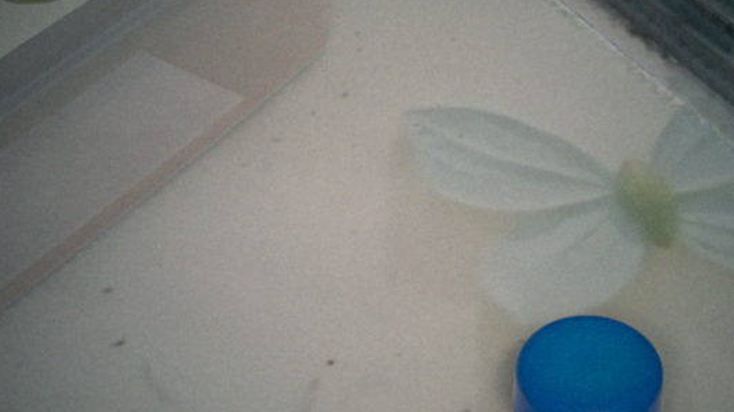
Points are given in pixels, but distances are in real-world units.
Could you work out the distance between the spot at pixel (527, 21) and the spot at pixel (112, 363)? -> 0.158 metres
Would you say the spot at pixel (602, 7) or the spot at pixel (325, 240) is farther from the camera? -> the spot at pixel (602, 7)
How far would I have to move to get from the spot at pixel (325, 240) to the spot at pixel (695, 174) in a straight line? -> 0.091 metres
